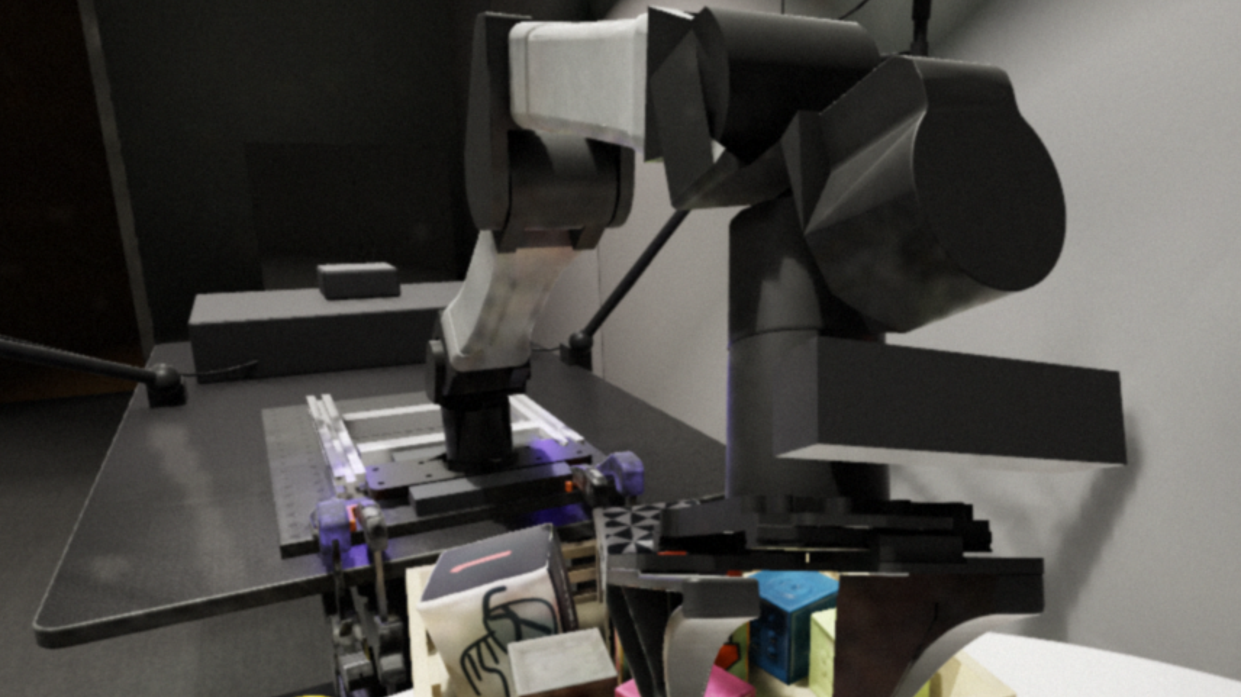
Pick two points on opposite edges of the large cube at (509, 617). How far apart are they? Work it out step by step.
Physical size ≈ 9.2 cm
Edges: (431, 638), (574, 601)
Size in the image = √((574 - 431)² + (638 - 601)²) = 148 px
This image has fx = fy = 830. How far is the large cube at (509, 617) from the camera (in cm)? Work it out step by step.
Distance from the camera = focal length · physical size / size in the image = 830 · 9.2 / 148 = 51.6 cm
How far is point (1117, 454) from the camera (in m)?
0.22
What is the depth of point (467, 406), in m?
0.75
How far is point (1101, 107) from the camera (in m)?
1.26
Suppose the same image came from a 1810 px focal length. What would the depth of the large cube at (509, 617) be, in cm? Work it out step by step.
Distance from the camera = focal length · physical size / size in the image = 1810 · 9.2 / 148 = 112.5 cm
